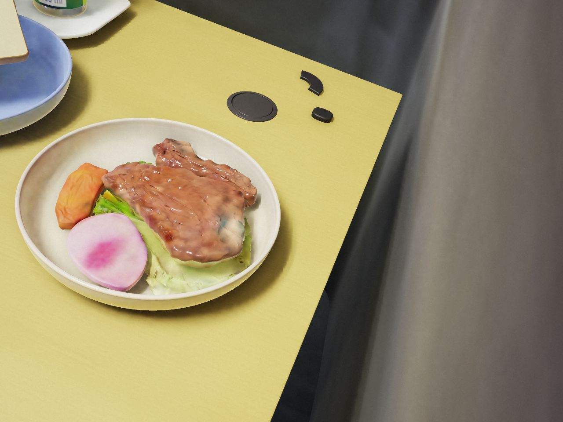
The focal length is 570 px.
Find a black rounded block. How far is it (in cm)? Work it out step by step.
Pixel: (325, 114)
Endpoints: (312, 111), (332, 119)
Size in the image = √((332 − 312)² + (119 − 111)²) = 22 px
Actual size ≈ 2.4 cm
Distance = focal length × actual size / size in the image = 570 × 2.4 / 22 = 62.2 cm
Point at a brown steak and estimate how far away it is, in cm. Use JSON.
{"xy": [173, 195], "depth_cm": 46.8}
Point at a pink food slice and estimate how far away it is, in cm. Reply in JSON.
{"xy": [118, 266], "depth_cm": 42.5}
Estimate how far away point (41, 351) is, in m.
0.387
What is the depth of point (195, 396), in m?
0.387
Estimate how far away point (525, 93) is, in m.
0.248
